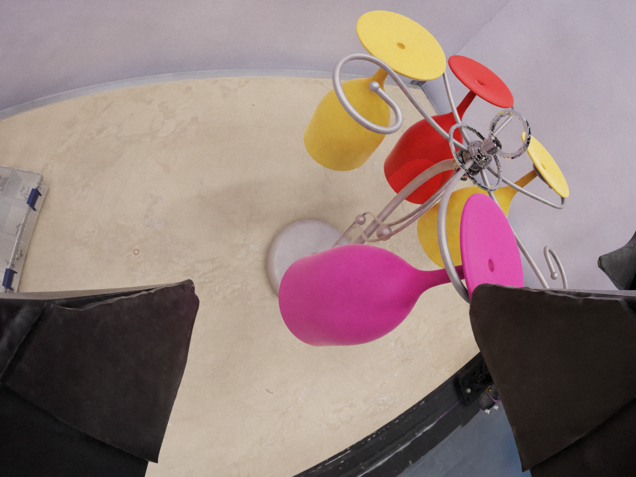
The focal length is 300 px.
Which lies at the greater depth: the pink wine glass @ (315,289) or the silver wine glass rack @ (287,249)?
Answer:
The silver wine glass rack is more distant.
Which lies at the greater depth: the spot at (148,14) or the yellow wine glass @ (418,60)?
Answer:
The spot at (148,14) is more distant.
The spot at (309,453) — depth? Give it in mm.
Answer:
About 372 mm from the camera.
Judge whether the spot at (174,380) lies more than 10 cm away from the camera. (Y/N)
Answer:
N
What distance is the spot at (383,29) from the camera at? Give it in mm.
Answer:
Looks like 190 mm.
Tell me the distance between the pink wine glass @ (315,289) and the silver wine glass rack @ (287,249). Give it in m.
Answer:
0.241 m
